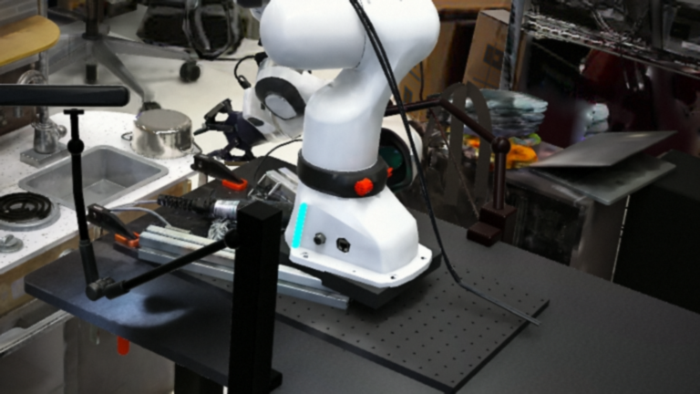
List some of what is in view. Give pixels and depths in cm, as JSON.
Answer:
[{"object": "silver pot", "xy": [149, 133], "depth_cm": 264.4}, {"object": "laptop", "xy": [621, 164], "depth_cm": 312.5}]

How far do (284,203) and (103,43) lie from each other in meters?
2.409

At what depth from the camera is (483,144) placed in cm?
295.9

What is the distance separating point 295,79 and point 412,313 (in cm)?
66.8

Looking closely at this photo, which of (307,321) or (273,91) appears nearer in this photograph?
(307,321)

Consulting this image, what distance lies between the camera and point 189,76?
450.9cm

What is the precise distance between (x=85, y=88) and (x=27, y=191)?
84.6 centimetres

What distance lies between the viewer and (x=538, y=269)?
2.101 m

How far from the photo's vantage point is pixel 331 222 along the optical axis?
6.213 feet

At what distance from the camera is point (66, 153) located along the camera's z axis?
2634mm

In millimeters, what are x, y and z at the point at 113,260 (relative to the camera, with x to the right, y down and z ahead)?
(-358, 96, 2011)

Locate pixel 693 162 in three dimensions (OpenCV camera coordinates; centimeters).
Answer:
(82.7, -8.2, 320.6)

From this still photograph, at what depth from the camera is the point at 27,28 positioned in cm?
256.4

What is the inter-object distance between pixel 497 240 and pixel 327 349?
0.442 meters

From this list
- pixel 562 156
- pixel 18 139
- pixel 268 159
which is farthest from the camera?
pixel 562 156

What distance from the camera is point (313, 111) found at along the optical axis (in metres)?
1.866

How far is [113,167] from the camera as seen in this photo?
8.806 ft

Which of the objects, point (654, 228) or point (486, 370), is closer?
point (486, 370)
